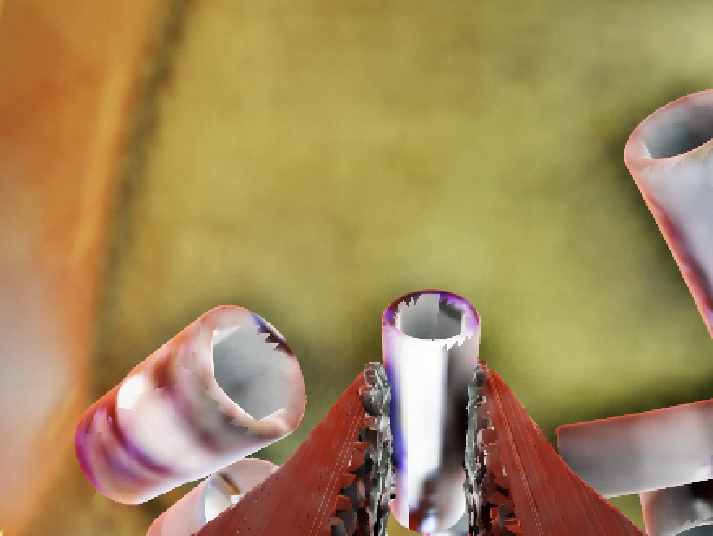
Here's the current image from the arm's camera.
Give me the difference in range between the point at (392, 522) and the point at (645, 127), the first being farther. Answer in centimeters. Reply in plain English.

6 cm, approximately.

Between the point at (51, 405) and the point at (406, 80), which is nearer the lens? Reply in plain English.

The closer one is the point at (406, 80).

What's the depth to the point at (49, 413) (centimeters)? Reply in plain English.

I'd say 10 cm.

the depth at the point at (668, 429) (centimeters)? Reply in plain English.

Estimated at 9 cm.

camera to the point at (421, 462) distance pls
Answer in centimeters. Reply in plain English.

Roughly 10 cm from the viewpoint.

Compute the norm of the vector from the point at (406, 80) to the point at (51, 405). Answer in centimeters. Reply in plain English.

Just about 8 cm.

